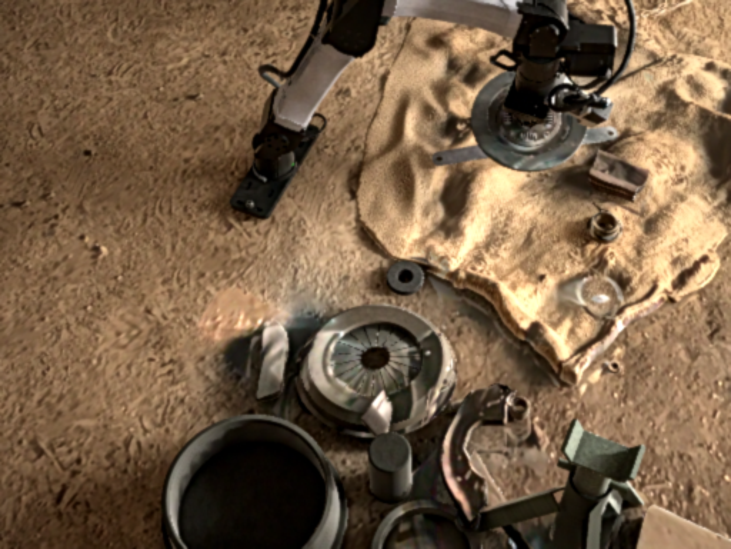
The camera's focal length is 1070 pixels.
1. What is the Euclidean distance between the dark grey ring @ (416, 273) and point (172, 198)?
a. 0.42 m
b. 0.25 m
a
2. In this picture, how far from the camera is the dark grey ring @ (416, 273)?
a. 1.63 m
b. 0.82 m
a
3. is the camera less than 3 m away from the grey clutch pressure plate @ (423, 345)
a. Yes
b. No
a
